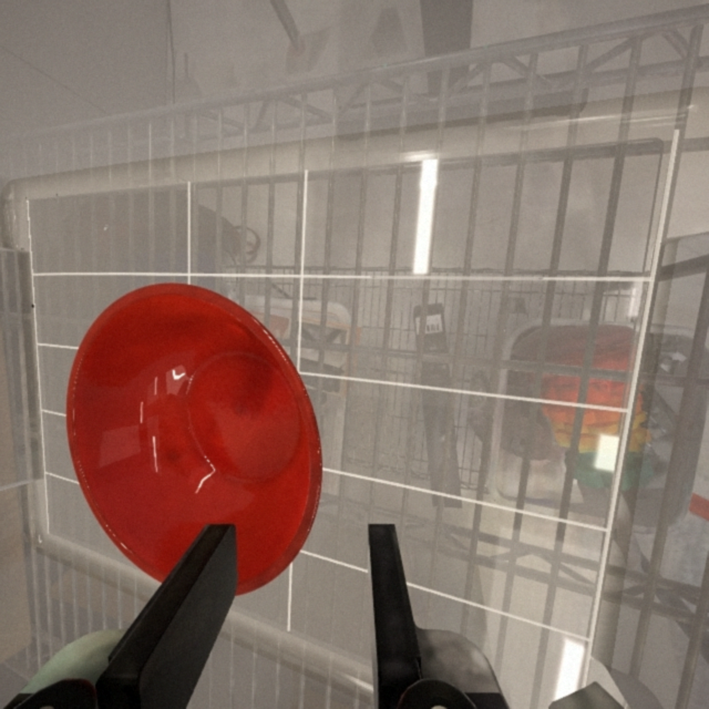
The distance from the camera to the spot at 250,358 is 19.3 centimeters.
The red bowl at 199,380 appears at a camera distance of 20.7 centimeters.
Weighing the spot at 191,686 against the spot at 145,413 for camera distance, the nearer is the spot at 191,686.
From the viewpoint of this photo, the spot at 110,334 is 16.5 centimeters away.
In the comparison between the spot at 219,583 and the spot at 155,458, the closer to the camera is the spot at 219,583.
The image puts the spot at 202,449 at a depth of 21.1 centimeters.
